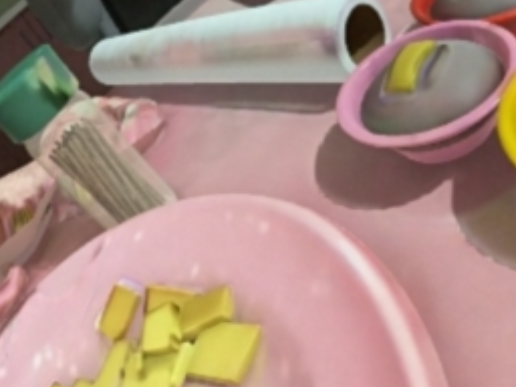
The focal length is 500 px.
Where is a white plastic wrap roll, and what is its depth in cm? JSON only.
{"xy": [275, 39], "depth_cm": 25.7}
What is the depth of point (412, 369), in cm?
11.4
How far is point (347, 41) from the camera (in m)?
0.28
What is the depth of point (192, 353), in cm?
16.1
